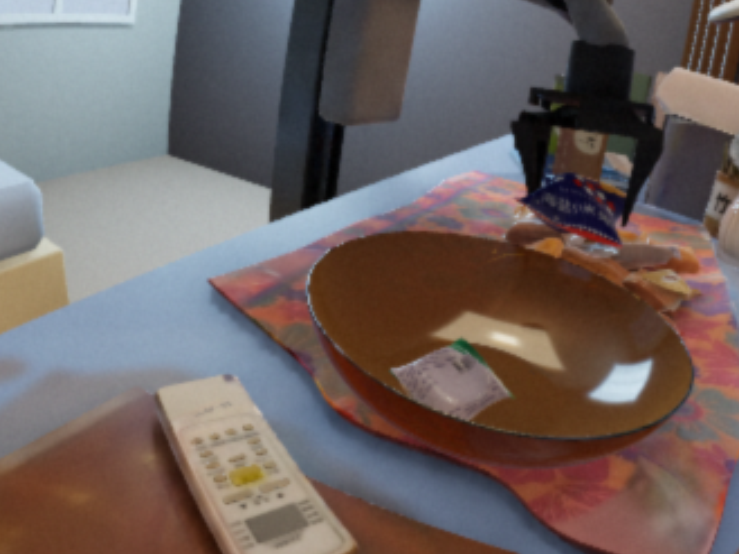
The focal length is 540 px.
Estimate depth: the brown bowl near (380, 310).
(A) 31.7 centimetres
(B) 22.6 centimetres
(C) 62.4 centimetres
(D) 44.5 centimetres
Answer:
D
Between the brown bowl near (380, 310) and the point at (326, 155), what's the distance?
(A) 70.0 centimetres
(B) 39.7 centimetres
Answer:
A
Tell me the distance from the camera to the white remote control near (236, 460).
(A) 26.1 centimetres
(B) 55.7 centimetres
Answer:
A
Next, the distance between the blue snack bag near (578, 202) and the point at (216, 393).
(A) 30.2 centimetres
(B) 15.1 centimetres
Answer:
A
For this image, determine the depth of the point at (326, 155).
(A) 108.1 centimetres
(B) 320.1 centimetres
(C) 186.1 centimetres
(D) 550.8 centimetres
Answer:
A
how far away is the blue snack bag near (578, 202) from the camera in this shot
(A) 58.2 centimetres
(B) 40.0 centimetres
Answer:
B
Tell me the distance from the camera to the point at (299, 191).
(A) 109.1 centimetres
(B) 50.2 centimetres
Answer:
A
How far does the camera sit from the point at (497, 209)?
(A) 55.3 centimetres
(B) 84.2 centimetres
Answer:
B
